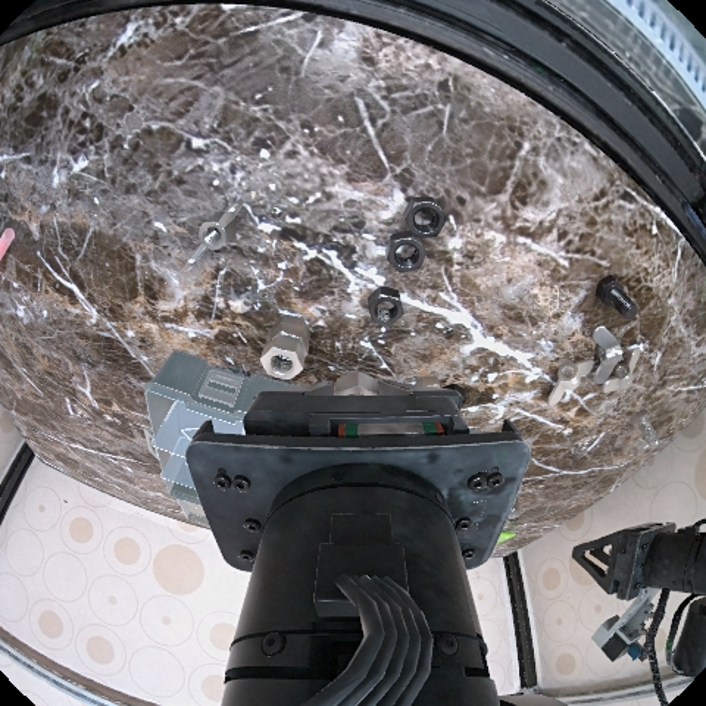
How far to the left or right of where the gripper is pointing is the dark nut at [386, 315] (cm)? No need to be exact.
2 centimeters right, approximately.
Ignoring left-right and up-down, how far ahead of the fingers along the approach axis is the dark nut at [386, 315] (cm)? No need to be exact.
Close to 3 centimeters.
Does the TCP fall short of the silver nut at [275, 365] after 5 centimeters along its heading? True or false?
False
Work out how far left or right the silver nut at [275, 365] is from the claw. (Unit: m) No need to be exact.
0.05 meters left.
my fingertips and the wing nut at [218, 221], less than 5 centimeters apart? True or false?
False
